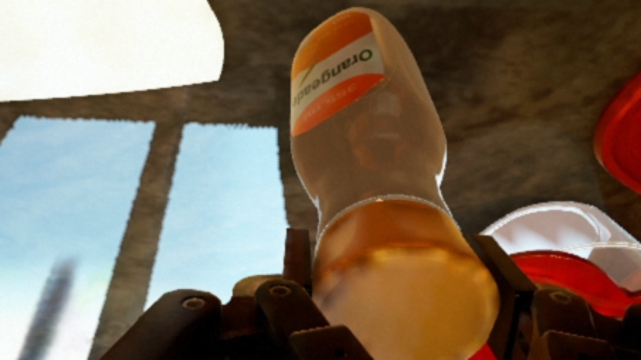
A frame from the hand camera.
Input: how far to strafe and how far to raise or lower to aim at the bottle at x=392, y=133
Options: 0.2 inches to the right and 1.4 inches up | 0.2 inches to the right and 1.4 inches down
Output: 0.2 inches to the right and 1.4 inches up
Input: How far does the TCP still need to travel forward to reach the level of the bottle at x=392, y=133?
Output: 0.8 inches
